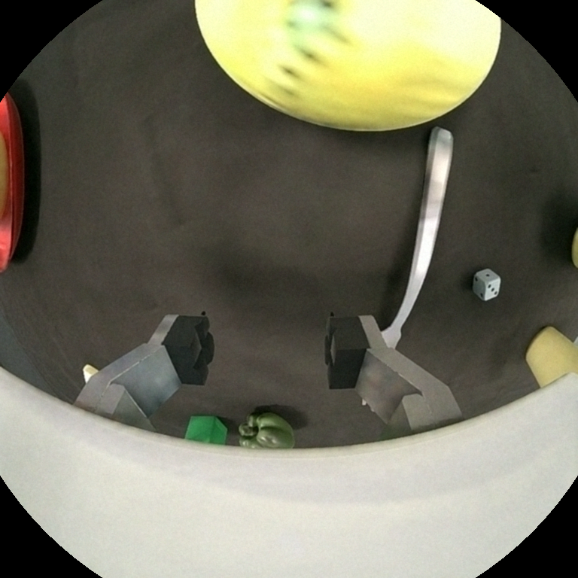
Input: Do you know how far the fingertips are from the thin grey utensil, in meters? Answer in a sentence.
Output: That's about 0.096 metres.
Input: Compute the lateral displacement of the dice from the center of the fingertips. Use meters. Tell me briefly.
Output: Around 0.140 metres right.
Input: How far is point (317, 170) laterally from where the fingertips are, in meters? Tell me briefly.
Output: Maybe 0.022 metres right.
